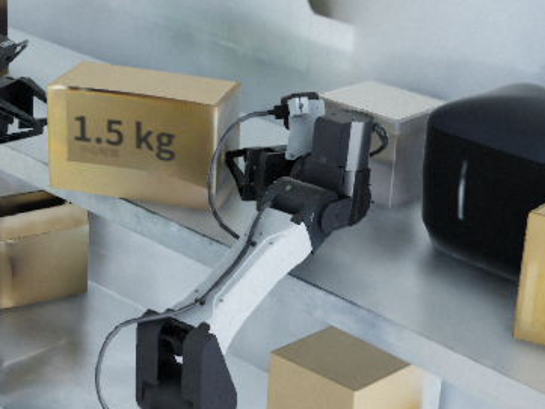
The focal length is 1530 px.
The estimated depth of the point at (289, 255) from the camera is 1.67 m.
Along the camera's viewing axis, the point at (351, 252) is 1.79 m out.
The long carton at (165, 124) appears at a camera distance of 1.86 m.
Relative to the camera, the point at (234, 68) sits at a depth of 2.29 m.
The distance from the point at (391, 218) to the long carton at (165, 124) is 0.30 m.
